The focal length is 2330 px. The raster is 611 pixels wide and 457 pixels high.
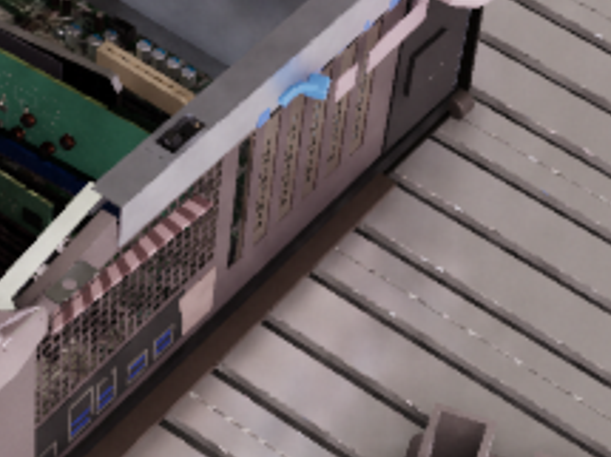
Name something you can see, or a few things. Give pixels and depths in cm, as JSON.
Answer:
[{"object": "graphics card", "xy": [38, 95], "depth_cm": 115.4}]

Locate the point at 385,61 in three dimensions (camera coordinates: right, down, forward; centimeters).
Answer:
(4.0, -8.4, 116.4)

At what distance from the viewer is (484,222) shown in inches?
48.23

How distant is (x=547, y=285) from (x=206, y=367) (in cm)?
18.8

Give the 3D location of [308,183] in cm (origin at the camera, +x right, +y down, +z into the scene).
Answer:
(0.1, -2.3, 117.5)

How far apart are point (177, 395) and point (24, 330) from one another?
0.622 ft

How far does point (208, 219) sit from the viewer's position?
108.6 cm

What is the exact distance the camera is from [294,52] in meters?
1.057

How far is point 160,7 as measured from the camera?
1.272 m

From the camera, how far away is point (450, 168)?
4.091 feet

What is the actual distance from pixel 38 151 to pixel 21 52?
0.195ft

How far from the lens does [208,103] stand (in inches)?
40.60

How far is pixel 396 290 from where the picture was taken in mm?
1190

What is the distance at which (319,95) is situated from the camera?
1074 millimetres
